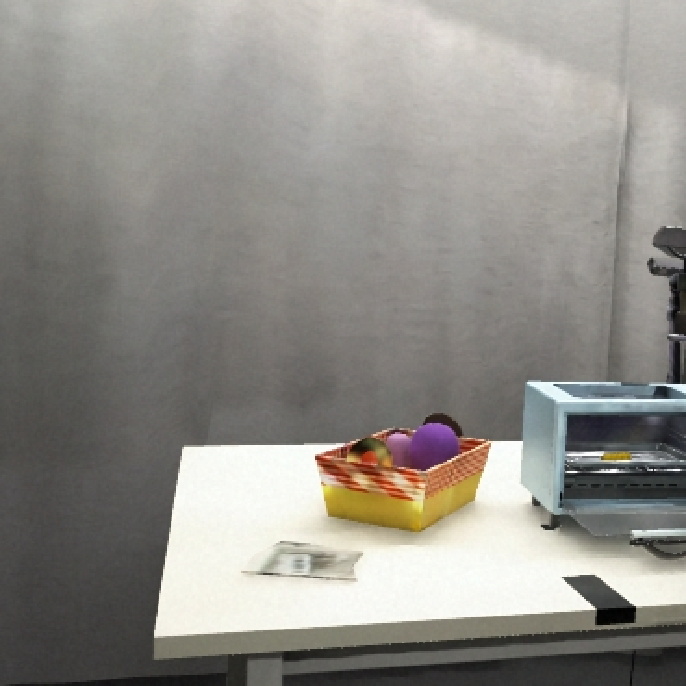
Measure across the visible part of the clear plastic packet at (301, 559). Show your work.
Real span ≈ 13.7 cm
Opposite edges: (252, 556), (354, 563)
Span in pixels = √((354 - 252)² + (563 - 556)²) = 102 px
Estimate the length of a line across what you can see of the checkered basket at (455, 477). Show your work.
Real span ≈ 29.1 cm
Opposite edges: (326, 507), (489, 451)
Span in pixels = √((489 - 326)² + (507 - 451)²) = 172 px
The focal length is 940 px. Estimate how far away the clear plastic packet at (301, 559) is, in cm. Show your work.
Distance from the camera = focal length · real span / span in pixels = 940 · 13.7 / 102 = 126.3 cm
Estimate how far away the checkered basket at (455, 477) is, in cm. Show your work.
Distance from the camera = focal length · real span / span in pixels = 940 · 29.1 / 172 = 159.0 cm
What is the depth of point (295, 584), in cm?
117.5
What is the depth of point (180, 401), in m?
2.343
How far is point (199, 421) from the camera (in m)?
2.356
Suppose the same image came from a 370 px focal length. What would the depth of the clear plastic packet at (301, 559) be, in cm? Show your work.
Distance from the camera = focal length · real span / span in pixels = 370 · 13.7 / 102 = 49.7 cm
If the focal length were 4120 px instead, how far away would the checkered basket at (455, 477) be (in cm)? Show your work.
Distance from the camera = focal length · real span / span in pixels = 4120 · 29.1 / 172 = 697.0 cm
